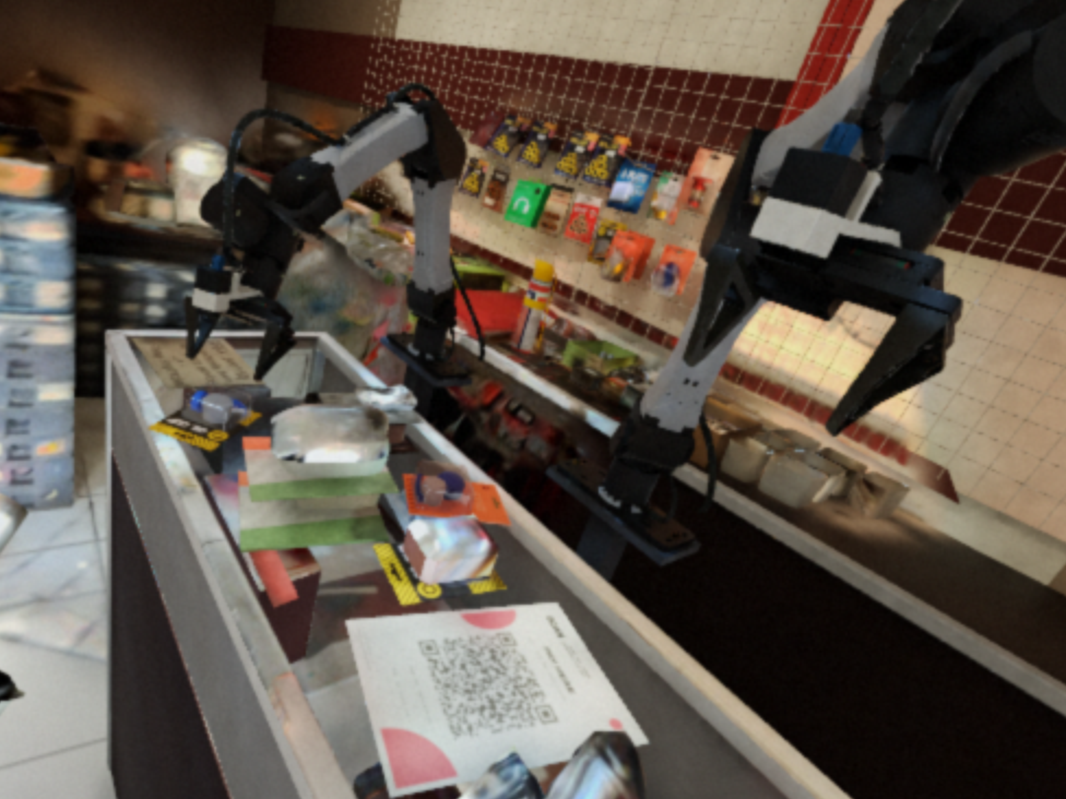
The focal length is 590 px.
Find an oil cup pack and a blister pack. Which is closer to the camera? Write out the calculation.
Oil cup pack: pixel (195, 426), depth ≈ 74.6 cm
Blister pack: pixel (330, 468), depth ≈ 59.0 cm
Depths: 59.0 < 74.6
Closer to the camera: blister pack
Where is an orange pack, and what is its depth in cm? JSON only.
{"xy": [667, 282], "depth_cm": 149.6}
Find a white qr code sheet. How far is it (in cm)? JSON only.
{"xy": [451, 730], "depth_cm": 45.0}
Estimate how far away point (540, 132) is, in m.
1.747
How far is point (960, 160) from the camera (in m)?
0.316
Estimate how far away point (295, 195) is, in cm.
75.5
